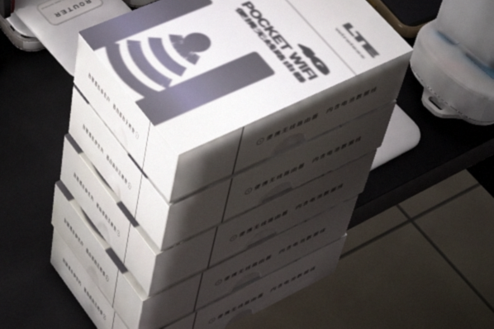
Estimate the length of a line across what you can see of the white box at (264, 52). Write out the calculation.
Real size ≈ 14.6 cm
Endpoints: (107, 125), (370, 4)
Apparent size = √((370 - 107)² + (125 - 4)²) = 289 px
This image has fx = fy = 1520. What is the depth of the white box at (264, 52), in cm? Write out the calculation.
Distance = focal length · real size / apparent size = 1520 · 14.6 / 289 = 76.8 cm
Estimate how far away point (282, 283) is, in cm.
84.6
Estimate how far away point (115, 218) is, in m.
0.76
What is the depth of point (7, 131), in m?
0.92
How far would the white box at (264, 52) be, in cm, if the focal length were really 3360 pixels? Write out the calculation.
Distance = focal length · real size / apparent size = 3360 · 14.6 / 289 = 169.7 cm
